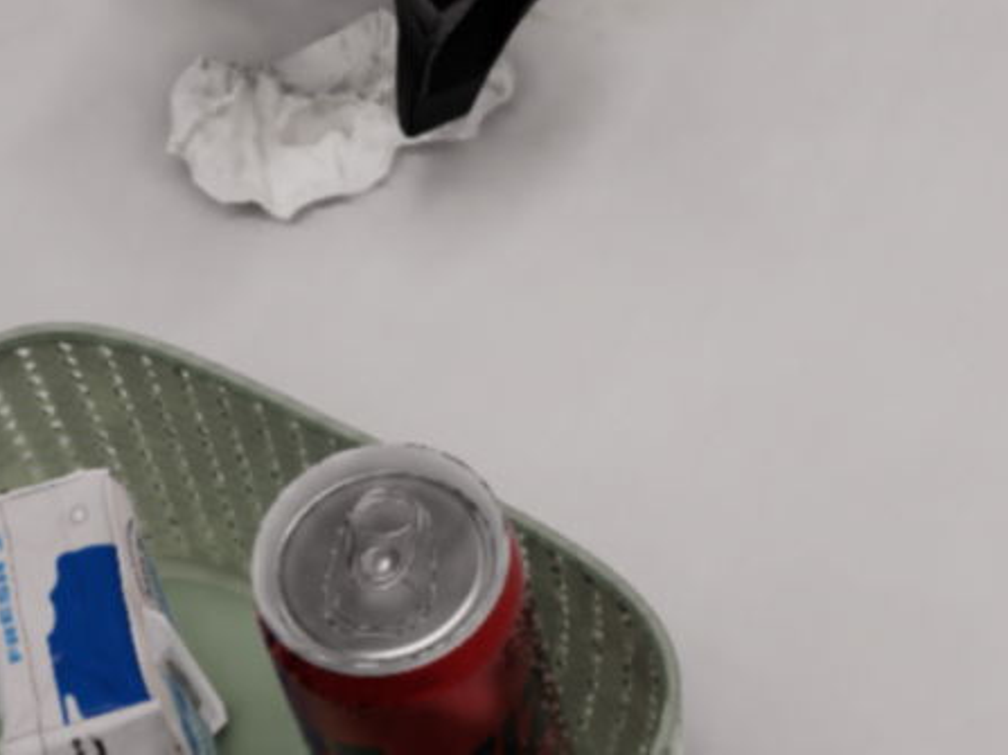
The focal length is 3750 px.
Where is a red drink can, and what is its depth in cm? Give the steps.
Location: (456, 643)
Edge pixels: (268, 654), (529, 583)
Apparent size = sqrt((529 - 268)^2 + (654 - 583)^2) = 270 px
True size ≈ 5.6 cm
Depth = focal length * true size / apparent size = 3750 * 5.6 / 270 = 77.8 cm
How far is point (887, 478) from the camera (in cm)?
95.1
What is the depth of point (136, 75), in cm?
106.4
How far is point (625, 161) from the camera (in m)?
1.023
